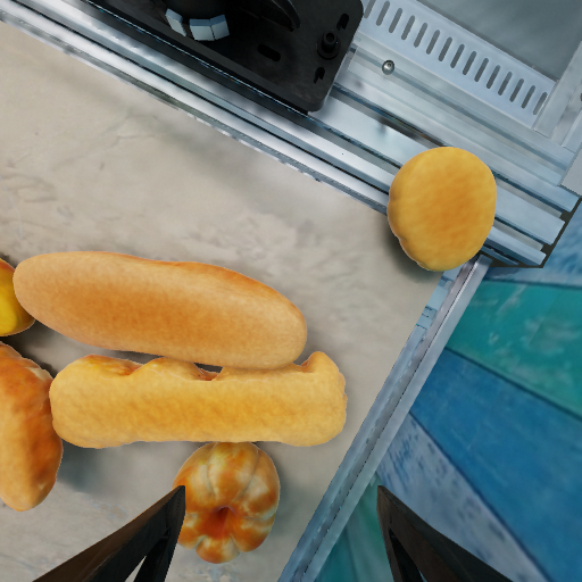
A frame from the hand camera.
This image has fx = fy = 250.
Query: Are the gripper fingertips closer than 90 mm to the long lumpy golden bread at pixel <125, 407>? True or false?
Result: False.
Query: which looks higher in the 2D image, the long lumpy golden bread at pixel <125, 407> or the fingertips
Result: In the 2D image, the long lumpy golden bread at pixel <125, 407> appears higher than the fingertips.
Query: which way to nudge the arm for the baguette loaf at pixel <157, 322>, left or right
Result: left
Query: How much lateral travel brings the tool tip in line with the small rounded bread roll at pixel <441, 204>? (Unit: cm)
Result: Just about 10.2 cm right.
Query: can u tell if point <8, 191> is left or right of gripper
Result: For point <8, 191>, it's left.
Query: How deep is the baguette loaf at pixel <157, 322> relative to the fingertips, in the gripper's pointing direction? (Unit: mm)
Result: The baguette loaf at pixel <157, 322> is 48 mm ahead.
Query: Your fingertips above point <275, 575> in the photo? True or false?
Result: True.
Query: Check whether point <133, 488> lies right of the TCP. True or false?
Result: False.
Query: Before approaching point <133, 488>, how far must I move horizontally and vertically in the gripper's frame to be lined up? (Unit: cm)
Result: The in-plane displacement from the gripper axis to point <133, 488> amounts to 13.8 cm left and 8.8 cm down.
